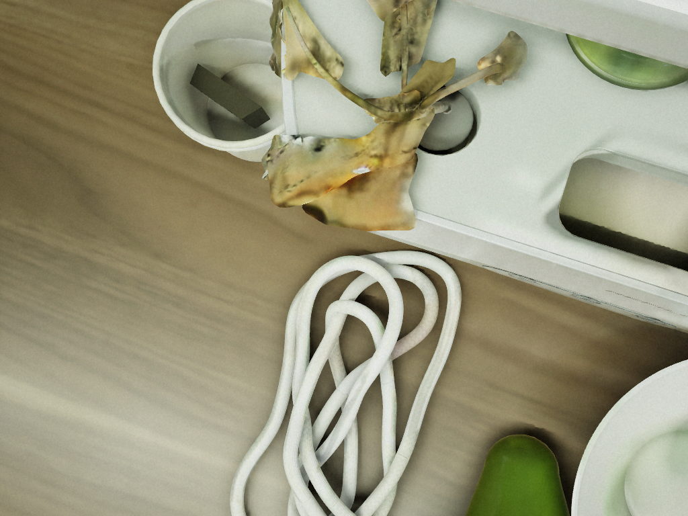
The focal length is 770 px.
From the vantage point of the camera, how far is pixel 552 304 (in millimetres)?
347

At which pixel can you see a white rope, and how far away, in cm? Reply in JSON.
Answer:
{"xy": [297, 349], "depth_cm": 33.9}

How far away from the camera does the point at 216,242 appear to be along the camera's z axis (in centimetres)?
35.4

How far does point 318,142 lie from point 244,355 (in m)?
0.17

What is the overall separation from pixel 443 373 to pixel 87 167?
0.620 feet

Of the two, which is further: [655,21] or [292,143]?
[292,143]

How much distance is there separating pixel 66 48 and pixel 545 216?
0.26 m

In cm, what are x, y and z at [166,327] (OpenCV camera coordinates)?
(-8.1, 3.2, 35.2)

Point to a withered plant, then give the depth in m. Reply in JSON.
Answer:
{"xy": [333, 169], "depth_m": 0.200}

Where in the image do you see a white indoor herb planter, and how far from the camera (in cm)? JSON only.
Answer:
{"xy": [551, 267], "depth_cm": 22.1}

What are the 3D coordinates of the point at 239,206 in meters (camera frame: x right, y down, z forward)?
(-0.048, -0.024, 0.355)

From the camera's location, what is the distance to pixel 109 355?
1.156 ft

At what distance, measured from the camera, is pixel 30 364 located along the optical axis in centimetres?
35.3

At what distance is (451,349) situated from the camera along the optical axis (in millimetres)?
347

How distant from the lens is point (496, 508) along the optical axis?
30.8 cm

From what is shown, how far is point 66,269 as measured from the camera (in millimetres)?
356

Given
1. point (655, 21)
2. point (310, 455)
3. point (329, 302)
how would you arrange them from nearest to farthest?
1. point (655, 21)
2. point (310, 455)
3. point (329, 302)

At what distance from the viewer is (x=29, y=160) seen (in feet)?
1.18

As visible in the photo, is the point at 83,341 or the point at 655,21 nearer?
the point at 655,21
